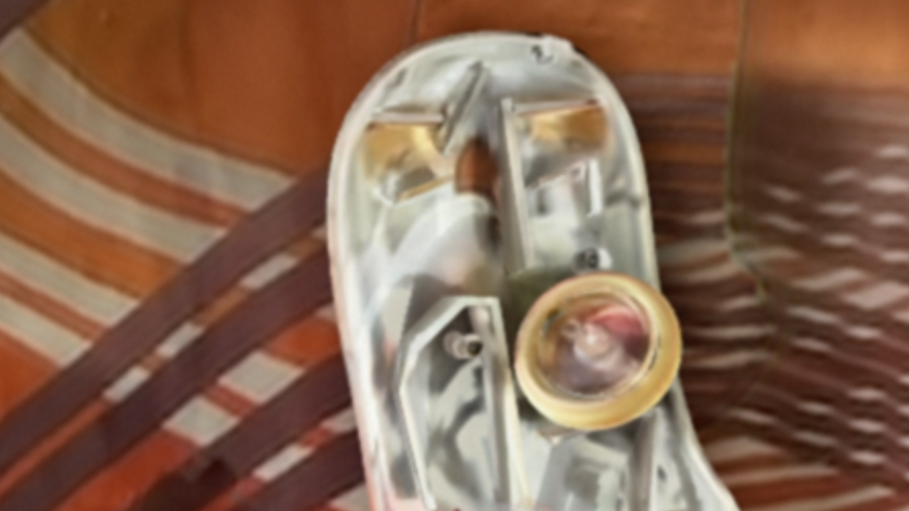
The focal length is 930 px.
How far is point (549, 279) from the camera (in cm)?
15.4
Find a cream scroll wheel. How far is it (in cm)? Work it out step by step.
Position in the image: (594, 347)
Edges: (538, 410), (657, 291)
Span in pixels = √((657 − 538)² + (410 − 291)²) = 168 px
Actual span ≈ 2.6 cm
Distance from the camera = focal length × actual span ÷ span in pixels = 930 × 2.6 ÷ 168 = 14.4 cm
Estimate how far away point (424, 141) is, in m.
0.142
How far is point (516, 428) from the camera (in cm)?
13.5
